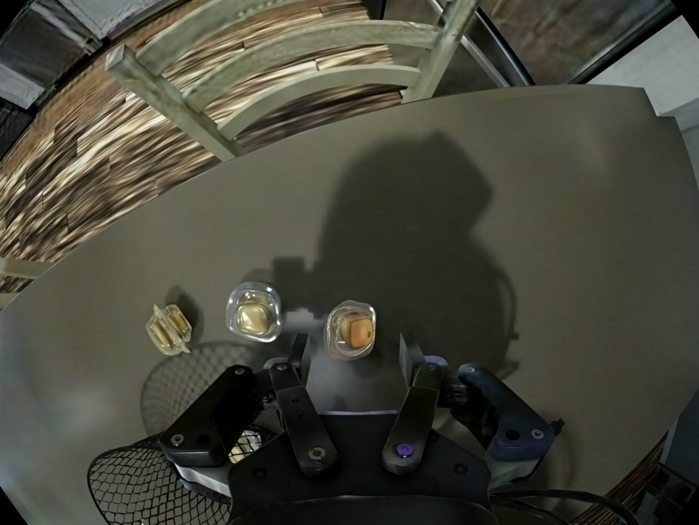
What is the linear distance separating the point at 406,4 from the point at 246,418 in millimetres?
1222

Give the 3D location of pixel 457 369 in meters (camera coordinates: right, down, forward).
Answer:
(0.092, 0.091, 0.221)

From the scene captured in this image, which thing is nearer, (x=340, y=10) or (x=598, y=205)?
(x=598, y=205)

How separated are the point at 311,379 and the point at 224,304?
0.307 ft

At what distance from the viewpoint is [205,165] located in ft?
3.67

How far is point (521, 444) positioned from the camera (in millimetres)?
69

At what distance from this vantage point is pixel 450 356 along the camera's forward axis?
0.726 feet

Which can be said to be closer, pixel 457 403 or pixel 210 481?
pixel 210 481

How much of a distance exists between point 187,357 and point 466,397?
0.23 m

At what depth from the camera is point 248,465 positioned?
0.07m

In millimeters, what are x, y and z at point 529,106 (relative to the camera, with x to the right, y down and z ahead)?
(186, -161, 223)

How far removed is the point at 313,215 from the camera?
0.719ft

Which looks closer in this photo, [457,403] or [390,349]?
[457,403]

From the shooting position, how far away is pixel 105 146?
1106 millimetres

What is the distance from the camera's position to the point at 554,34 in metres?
0.32

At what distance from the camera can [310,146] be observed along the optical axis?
0.719 feet

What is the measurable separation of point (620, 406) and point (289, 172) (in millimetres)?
493

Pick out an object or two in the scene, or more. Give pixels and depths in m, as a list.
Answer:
- black wire basket (100, 456): 0.108 m
- packaged snack (251, 315): 0.184 m
- wooden chair (137, 77): 0.204 m
